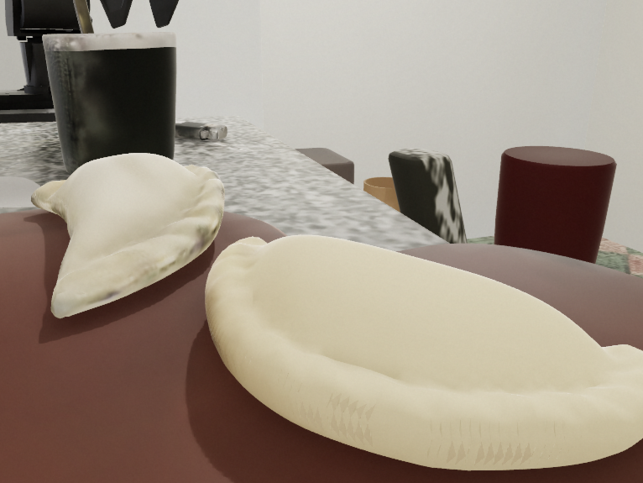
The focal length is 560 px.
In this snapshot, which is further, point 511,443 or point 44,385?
point 44,385

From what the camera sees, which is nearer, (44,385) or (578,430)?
(578,430)

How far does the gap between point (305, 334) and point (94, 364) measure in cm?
4.8

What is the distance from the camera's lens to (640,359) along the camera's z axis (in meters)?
0.099

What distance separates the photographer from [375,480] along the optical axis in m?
0.087

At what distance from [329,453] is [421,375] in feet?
0.067

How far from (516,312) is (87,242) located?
10.4cm

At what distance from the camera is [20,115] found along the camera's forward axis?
61.5cm

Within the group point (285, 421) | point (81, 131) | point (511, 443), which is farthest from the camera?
point (81, 131)

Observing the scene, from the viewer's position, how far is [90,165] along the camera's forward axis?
0.179 metres

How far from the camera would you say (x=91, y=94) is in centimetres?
30.5

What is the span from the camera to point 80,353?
0.394 ft

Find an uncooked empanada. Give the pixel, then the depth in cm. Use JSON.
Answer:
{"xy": [122, 214], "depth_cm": 15.0}

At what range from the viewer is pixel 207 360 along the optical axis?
0.387 feet

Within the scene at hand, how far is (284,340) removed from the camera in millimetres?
96

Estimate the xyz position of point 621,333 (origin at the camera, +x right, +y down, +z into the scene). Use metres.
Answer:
(0.070, 0.021, 0.130)

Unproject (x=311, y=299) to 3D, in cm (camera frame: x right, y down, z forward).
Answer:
(-0.2, 1.0, 10.1)

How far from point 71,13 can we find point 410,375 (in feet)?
2.208

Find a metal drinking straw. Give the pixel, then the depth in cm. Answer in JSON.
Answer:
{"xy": [84, 24], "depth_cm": 34.1}
